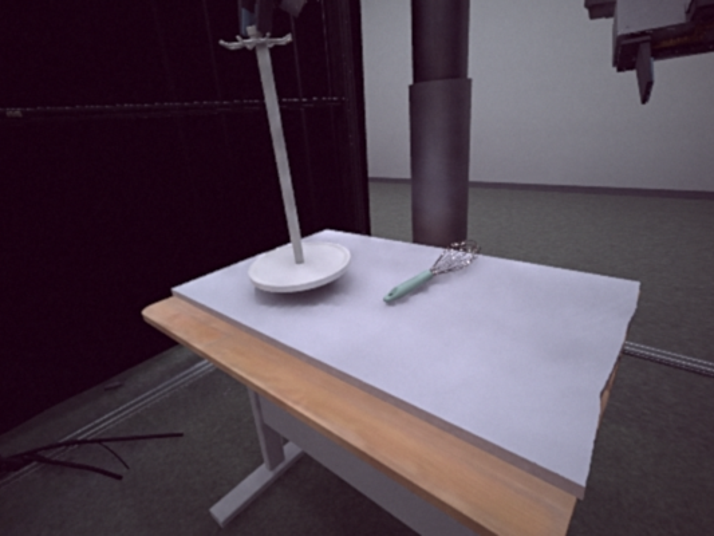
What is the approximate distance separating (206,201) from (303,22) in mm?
1106

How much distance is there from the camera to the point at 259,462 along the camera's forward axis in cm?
115.4

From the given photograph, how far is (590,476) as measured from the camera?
1036 millimetres

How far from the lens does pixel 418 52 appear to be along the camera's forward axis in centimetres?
90.1

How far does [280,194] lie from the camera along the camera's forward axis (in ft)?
6.96

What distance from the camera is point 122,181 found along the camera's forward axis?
4.798 ft

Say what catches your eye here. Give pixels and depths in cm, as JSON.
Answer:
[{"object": "whisk", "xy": [422, 279], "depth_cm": 73.0}, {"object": "white stand", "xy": [286, 276], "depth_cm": 72.3}]

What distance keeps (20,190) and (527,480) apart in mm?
1597

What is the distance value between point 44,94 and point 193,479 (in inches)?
52.64

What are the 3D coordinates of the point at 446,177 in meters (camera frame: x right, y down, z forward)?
(0.228, -0.230, 0.969)

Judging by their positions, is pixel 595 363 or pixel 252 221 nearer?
pixel 595 363

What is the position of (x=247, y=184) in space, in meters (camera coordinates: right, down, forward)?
(-0.571, -0.434, 1.961)

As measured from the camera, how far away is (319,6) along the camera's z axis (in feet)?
6.65

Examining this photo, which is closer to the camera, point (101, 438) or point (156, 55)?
point (101, 438)

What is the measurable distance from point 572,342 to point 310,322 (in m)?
0.40

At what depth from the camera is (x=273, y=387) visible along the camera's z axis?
1.720 feet

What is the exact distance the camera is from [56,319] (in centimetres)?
137.1
